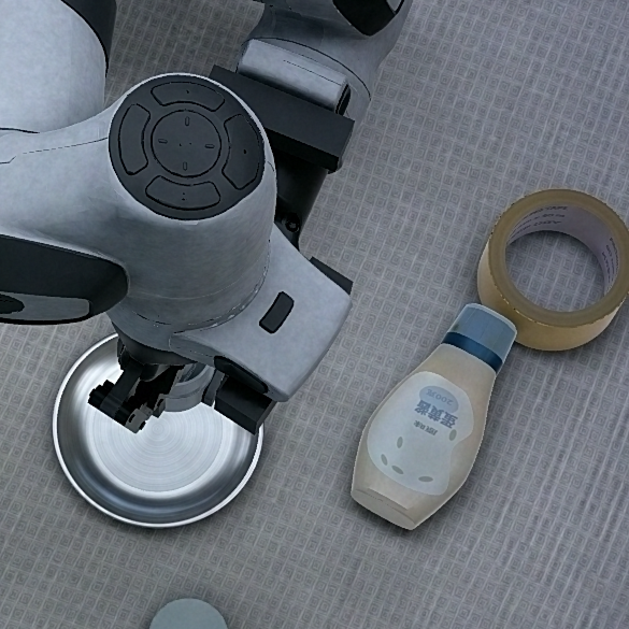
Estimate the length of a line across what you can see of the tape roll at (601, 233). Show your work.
Actual size: about 10.7 cm
Edge pixels: (553, 188), (553, 350)
Size in the image = 350 - 188 = 162 px
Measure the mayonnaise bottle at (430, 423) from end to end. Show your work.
Actual size: about 12.9 cm
Edge pixels: (383, 518), (472, 339)
Size in the image = sqrt((472 - 383)^2 + (518 - 339)^2) = 200 px
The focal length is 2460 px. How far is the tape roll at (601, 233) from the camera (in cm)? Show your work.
Distance from the camera = focal length * actual size / size in the image = 2460 * 10.7 / 162 = 162.5 cm
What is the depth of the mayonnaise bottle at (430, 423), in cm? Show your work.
Distance from the camera = focal length * actual size / size in the image = 2460 * 12.9 / 200 = 158.7 cm
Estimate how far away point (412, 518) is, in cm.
157.5
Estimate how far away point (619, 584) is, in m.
1.599
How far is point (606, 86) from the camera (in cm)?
169.1
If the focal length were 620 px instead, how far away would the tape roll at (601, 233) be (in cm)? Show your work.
Distance from the camera = focal length * actual size / size in the image = 620 * 10.7 / 162 = 41.0 cm
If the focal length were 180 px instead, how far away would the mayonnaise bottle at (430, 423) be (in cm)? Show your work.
Distance from the camera = focal length * actual size / size in the image = 180 * 12.9 / 200 = 11.6 cm
